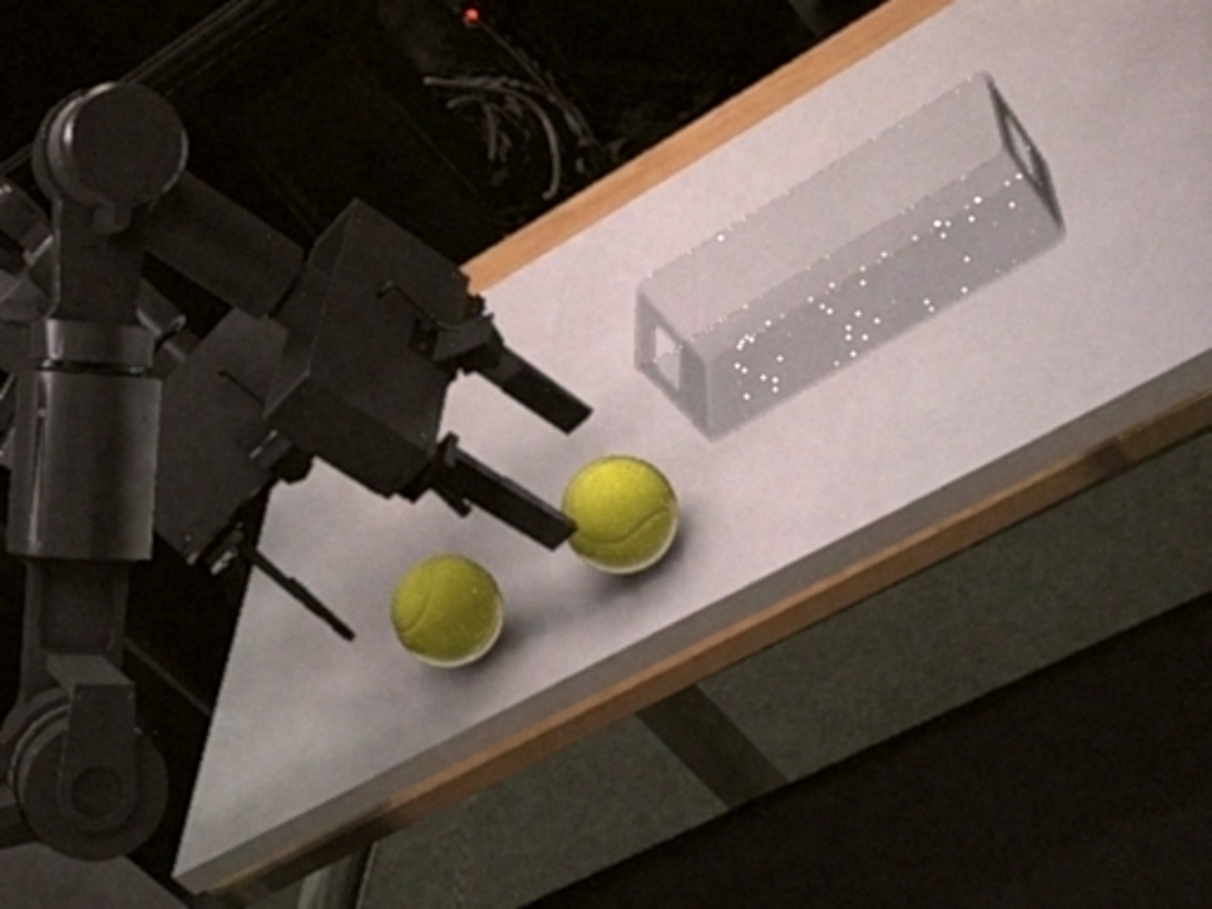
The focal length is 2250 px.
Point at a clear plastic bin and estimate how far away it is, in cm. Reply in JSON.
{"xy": [756, 278], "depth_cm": 139.3}
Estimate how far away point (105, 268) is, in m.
1.14
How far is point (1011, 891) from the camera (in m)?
1.22
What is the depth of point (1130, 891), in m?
1.17
